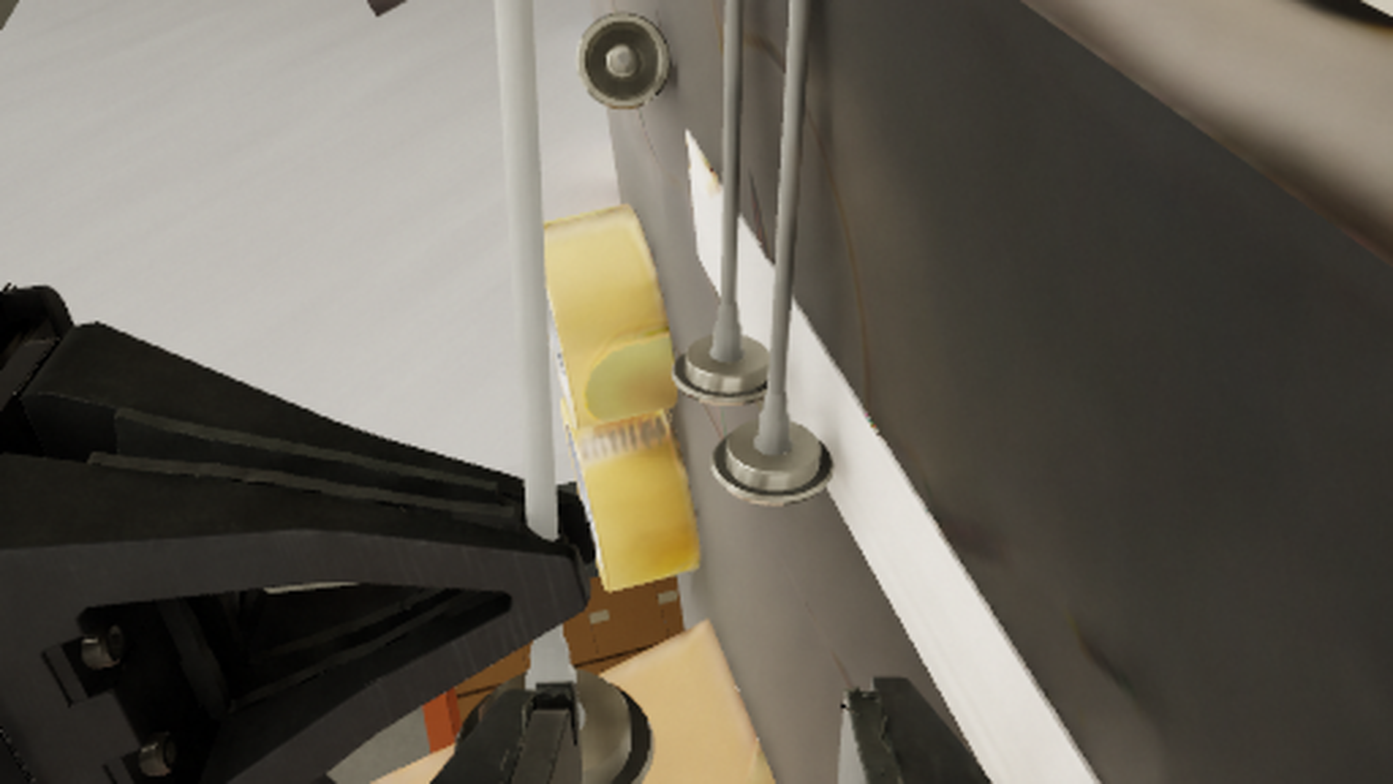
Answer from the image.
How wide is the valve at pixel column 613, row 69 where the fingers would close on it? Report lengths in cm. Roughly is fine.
3 centimetres
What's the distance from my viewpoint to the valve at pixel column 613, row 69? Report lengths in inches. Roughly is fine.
18 inches
